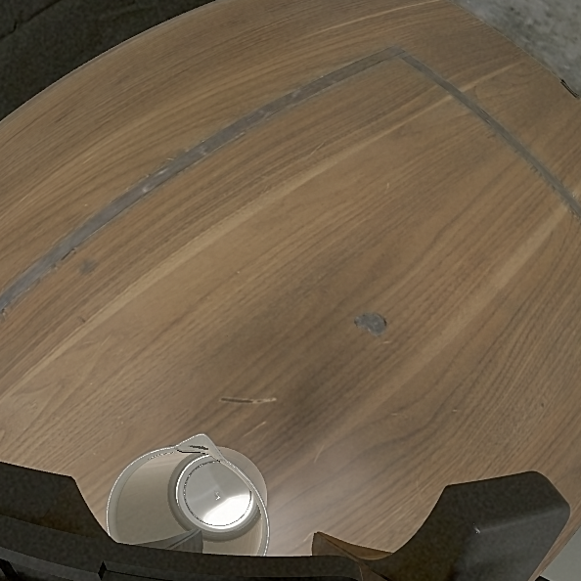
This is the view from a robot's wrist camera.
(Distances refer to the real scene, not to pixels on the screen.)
* **Distance (pixel (577, 242), pixel (549, 70)):** 31.1cm.
* **greater camera distance (pixel (103, 373), pixel (549, 70)):** Pixel (549, 70).
* **camera-to-pixel (103, 390) distance:** 25.2cm.
